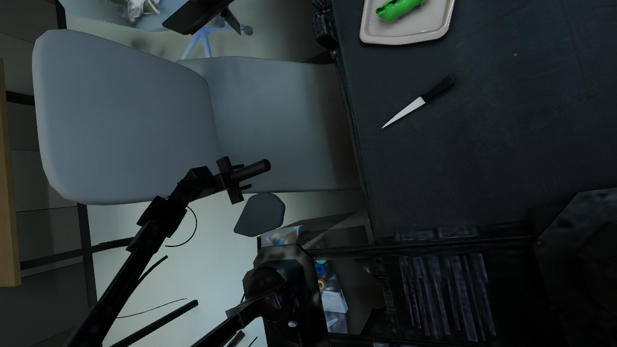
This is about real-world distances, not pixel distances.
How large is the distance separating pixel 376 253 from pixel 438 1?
1.461 feet

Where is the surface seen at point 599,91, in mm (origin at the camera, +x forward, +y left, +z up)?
(312, -388, 110)

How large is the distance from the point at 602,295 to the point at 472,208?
0.154m

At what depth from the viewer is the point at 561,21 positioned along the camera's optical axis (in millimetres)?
328

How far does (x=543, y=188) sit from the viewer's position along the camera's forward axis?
13.27 inches

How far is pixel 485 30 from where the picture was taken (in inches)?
14.41

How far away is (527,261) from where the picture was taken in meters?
0.346

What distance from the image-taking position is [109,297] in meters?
0.252

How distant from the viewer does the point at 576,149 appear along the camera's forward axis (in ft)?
1.056

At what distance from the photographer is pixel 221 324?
13.54 inches

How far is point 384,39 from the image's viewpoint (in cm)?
42.2

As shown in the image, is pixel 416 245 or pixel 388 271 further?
pixel 388 271

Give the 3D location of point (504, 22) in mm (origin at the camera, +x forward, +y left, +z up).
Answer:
(355, -298, 229)

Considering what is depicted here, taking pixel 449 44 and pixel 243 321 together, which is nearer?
pixel 243 321

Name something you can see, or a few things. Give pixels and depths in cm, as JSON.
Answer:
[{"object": "knife", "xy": [444, 85], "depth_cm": 38.1}, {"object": "green pea pod", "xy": [397, 9], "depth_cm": 39.8}]

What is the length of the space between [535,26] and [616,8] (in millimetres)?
80

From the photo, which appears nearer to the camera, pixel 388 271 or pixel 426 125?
pixel 426 125

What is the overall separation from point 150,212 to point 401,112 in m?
0.428
